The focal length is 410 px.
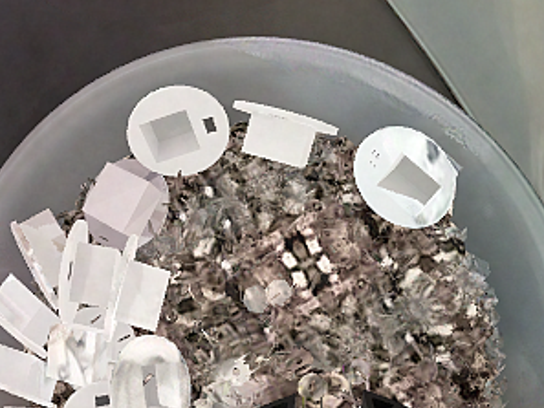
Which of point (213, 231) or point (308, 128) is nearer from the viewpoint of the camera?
point (308, 128)

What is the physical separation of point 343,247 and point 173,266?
63mm

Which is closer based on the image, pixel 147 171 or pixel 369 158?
pixel 369 158

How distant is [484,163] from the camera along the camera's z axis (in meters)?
0.124

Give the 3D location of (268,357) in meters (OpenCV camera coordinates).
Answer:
(-0.002, 0.052, 0.135)

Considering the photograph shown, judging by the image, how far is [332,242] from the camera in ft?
0.487

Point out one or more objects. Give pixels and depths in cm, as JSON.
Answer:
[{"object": "white disc", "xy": [416, 198], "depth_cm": 14.2}]

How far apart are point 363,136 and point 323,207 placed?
0.034m

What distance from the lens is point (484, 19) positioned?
4.46 inches

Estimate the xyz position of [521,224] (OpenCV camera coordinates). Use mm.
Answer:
(83, 5, 120)

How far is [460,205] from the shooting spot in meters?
0.144

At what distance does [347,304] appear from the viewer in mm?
138

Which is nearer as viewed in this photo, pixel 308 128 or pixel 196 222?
pixel 308 128

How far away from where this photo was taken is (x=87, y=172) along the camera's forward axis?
0.163 meters

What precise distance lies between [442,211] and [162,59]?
0.110 metres

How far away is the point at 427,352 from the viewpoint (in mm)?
133

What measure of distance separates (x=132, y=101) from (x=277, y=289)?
8.9cm

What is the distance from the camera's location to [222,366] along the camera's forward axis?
0.140 m
